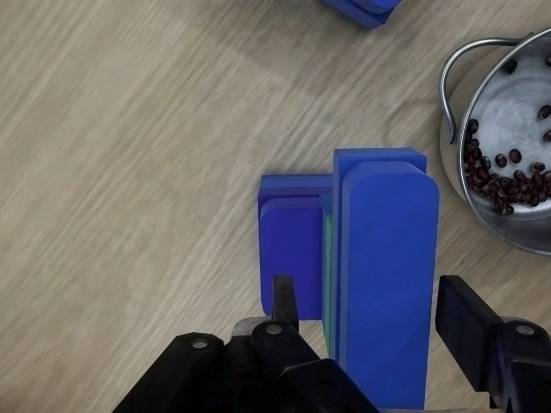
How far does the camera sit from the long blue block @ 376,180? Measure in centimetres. Its depth is about 15.1 cm.
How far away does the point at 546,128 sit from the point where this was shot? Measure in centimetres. The depth is 29.4 cm.
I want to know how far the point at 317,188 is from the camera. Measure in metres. About 0.263 m from the camera.
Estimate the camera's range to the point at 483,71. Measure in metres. That's 0.253 m.
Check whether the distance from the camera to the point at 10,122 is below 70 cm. Yes
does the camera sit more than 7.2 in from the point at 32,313 Yes
